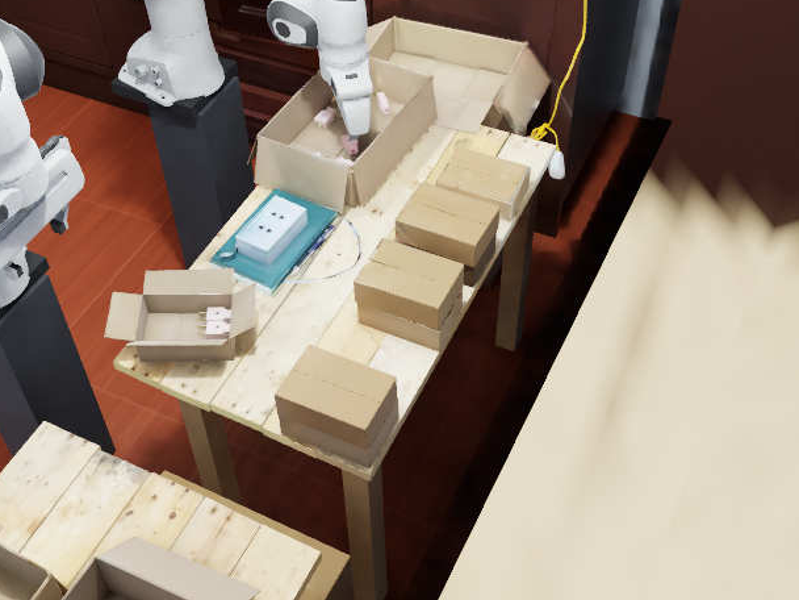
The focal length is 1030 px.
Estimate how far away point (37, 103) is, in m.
3.073
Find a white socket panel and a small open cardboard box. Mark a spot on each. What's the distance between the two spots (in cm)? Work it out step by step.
White socket panel: at (283, 217), depth ≈ 178.1 cm
Small open cardboard box: at (166, 330), depth ≈ 168.1 cm
Offset in the image plane ≈ 26.4 cm
Depth offset = 178.1 - 168.1 = 10.0 cm
Total distance = √(offset in the image plane² + depth offset²) = √(26.4² + 10.0²) = 28.2 cm
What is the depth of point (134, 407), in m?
2.267
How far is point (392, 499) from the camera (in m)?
2.060
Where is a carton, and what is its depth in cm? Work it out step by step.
Pixel: (356, 412)
Opposite edges: (286, 375), (387, 415)
Size in pixels = √((387 - 286)² + (415 - 375)²) = 109 px
True size ≈ 15.4 cm
Distance from the camera = focal length × true size / size in pixels = 1030 × 15.4 / 109 = 145.5 cm
